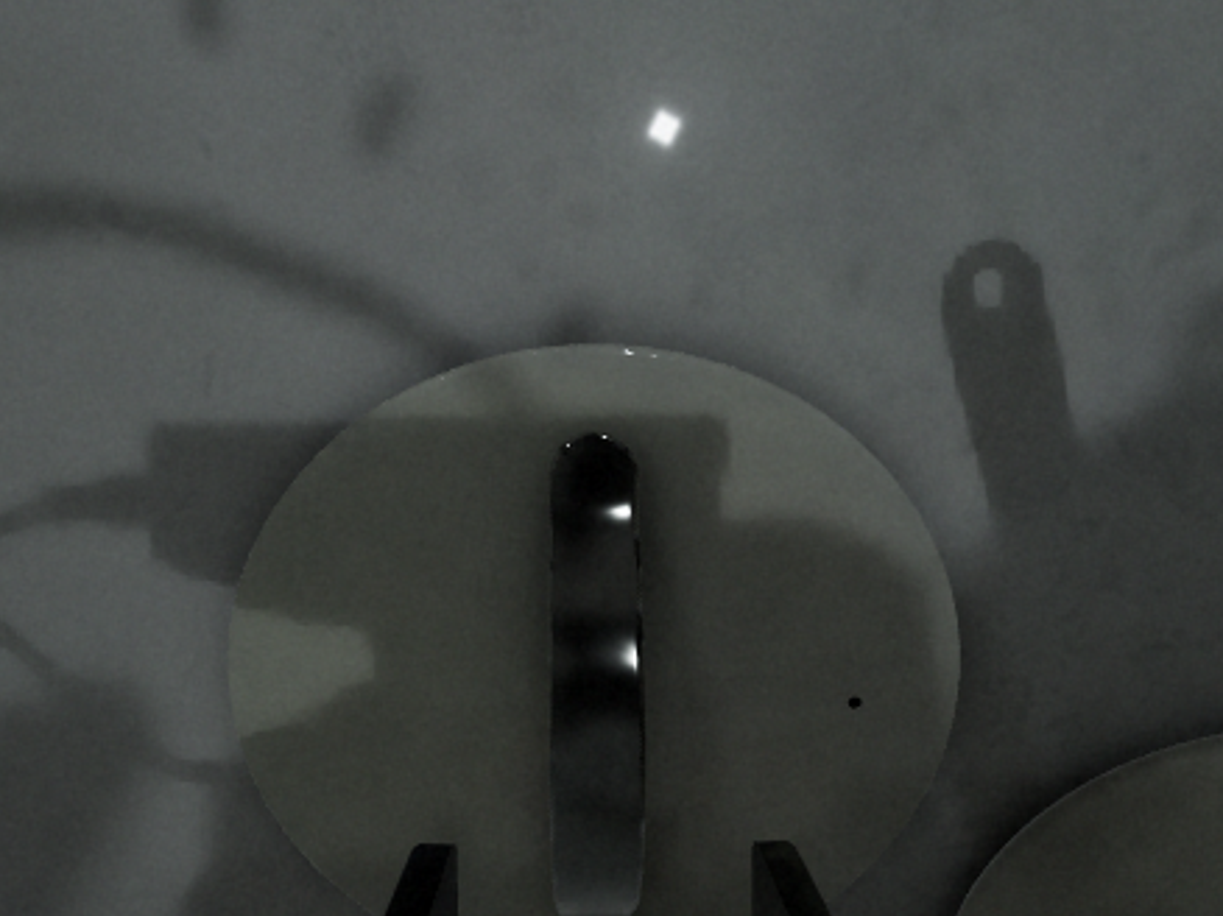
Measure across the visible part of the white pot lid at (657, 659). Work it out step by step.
Actual size ≈ 19.8 cm
Endpoints: (228, 659), (959, 659)
Size in pixels = 959 - 228 = 731 px
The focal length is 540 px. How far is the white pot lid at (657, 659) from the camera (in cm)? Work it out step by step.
Distance from the camera = focal length · actual size / size in pixels = 540 · 19.8 / 731 = 14.6 cm
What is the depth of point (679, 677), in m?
0.146
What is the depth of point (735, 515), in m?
0.135
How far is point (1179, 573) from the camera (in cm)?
15.7
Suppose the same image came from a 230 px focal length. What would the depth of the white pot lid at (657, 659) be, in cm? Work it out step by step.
Distance from the camera = focal length · actual size / size in pixels = 230 · 19.8 / 731 = 6.2 cm
